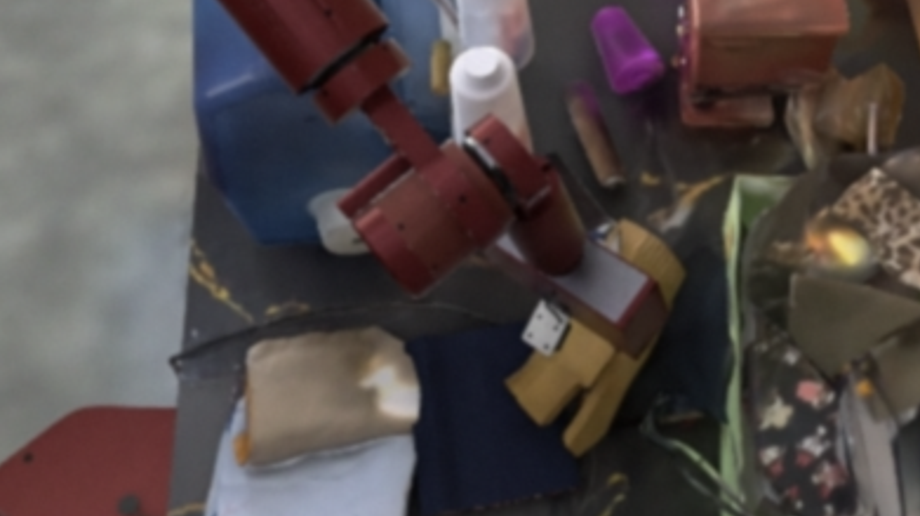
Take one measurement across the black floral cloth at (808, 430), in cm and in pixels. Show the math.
Physical span: about 7.0 cm
Opposite edges: (753, 444), (842, 423)
Span in the image = sqrt((842 - 753)^2 + (444 - 423)^2) = 91 px
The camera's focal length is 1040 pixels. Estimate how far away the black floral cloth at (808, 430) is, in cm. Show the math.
Depth = focal length * physical span / span in the image = 1040 * 7.0 / 91 = 80.0 cm
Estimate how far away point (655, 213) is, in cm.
101.0
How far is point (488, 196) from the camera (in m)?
0.571
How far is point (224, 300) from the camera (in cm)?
96.5
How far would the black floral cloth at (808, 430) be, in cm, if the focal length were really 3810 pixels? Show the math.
Depth = focal length * physical span / span in the image = 3810 * 7.0 / 91 = 293.1 cm
